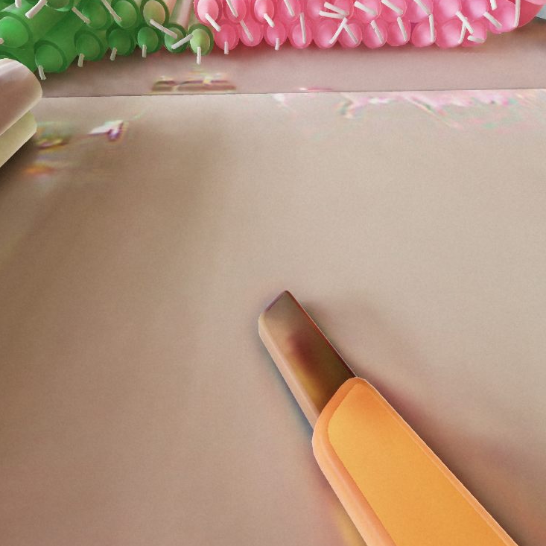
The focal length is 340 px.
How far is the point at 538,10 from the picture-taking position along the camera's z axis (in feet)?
1.176

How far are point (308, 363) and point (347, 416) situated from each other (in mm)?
20

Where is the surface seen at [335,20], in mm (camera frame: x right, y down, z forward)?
(56, -226, 307)

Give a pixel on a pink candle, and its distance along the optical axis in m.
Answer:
[208,5], 0.265 m

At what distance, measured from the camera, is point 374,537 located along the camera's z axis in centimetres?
7.4

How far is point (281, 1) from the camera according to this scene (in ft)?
0.961

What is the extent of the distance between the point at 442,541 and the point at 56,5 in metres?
0.337

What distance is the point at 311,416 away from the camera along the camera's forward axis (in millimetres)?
95

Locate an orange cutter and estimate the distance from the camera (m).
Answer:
[393, 477], 0.080 m

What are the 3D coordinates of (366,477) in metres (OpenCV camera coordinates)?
(0.022, 0.049, 0.080)

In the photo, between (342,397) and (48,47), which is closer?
(342,397)

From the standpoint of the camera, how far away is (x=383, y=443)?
8.5 cm

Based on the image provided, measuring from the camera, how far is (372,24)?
288mm

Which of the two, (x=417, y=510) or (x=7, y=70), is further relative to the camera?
(x=7, y=70)

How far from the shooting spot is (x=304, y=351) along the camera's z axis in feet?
0.347

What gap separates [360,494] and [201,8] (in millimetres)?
325

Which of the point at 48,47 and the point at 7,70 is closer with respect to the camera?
the point at 7,70

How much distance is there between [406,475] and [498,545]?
0.069ft

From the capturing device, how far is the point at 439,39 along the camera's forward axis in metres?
0.323
